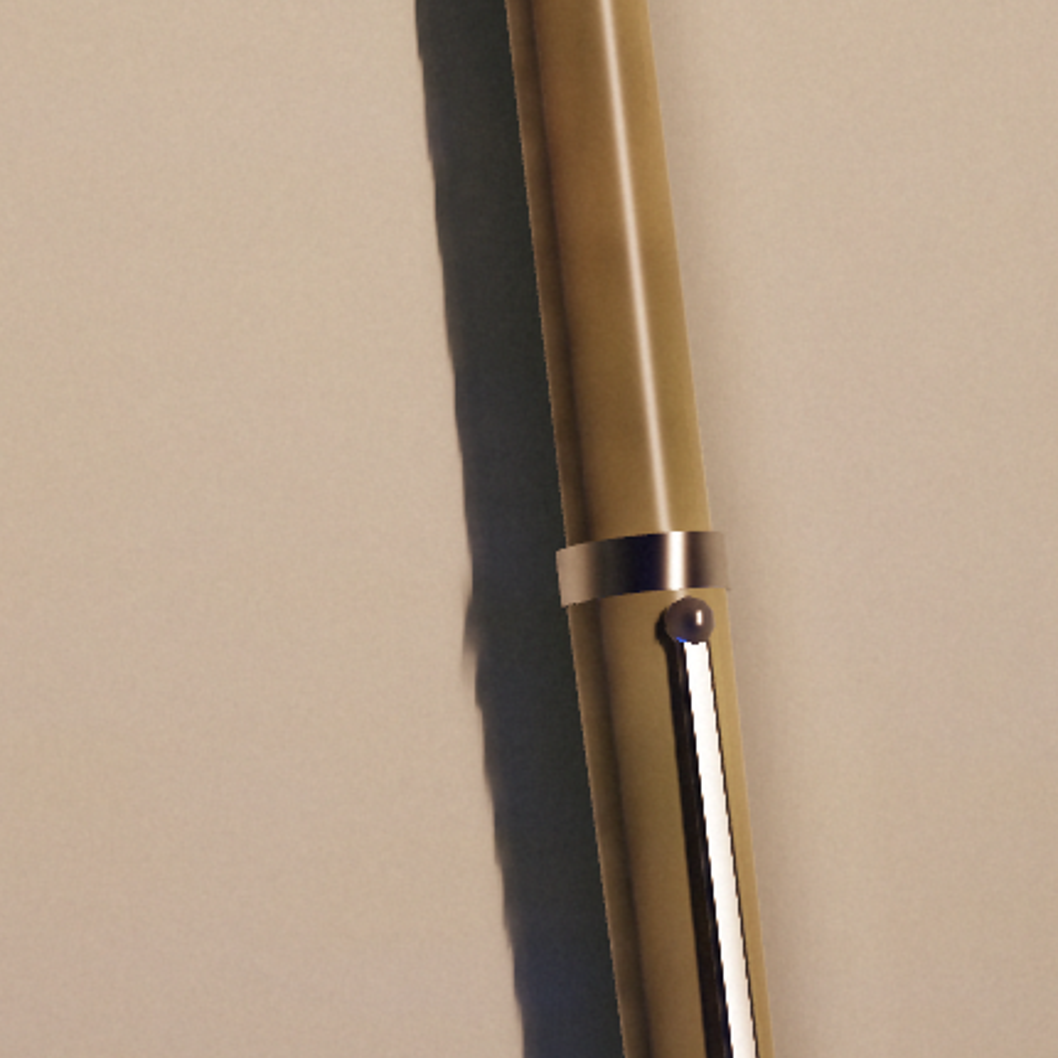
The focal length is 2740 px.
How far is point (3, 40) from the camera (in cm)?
21.2
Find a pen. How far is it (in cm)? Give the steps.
Position in the image: (665, 953)
Edge pixels: (546, 354), (688, 338)
Size in the image = √((688 - 546)² + (354 - 338)²) = 143 px
Physical size ≈ 1.0 cm
Distance from the camera = focal length · physical size / size in the image = 2740 · 1.0 / 143 = 19.2 cm
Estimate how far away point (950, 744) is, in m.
0.20
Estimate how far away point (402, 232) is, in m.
0.21
